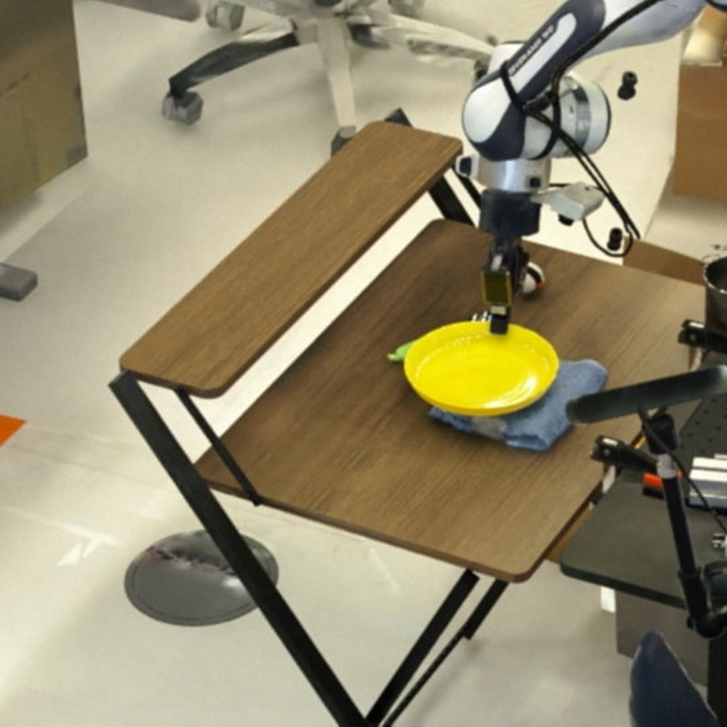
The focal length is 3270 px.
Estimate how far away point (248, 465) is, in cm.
388.1
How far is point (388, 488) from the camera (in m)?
3.834
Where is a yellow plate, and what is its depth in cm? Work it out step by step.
Pixel: (467, 360)
Edges: (404, 368), (557, 368)
Size in pixels = 557 - 404 = 153 px
Actual size ≈ 18.4 cm
Depth = focal length × actual size / size in pixels = 3270 × 18.4 / 153 = 393.3 cm
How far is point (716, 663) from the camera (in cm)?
399.6
